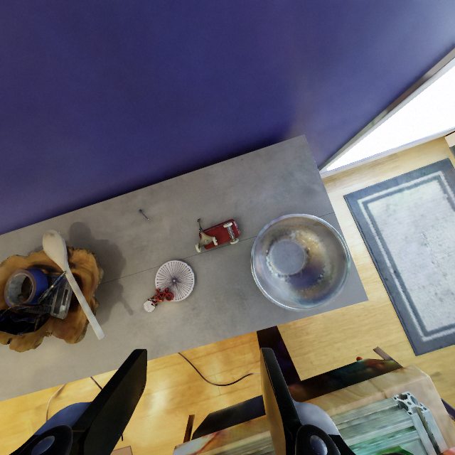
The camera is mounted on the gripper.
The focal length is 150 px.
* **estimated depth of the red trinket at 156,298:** 389 mm
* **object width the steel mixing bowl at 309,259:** 197 mm
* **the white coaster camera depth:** 394 mm
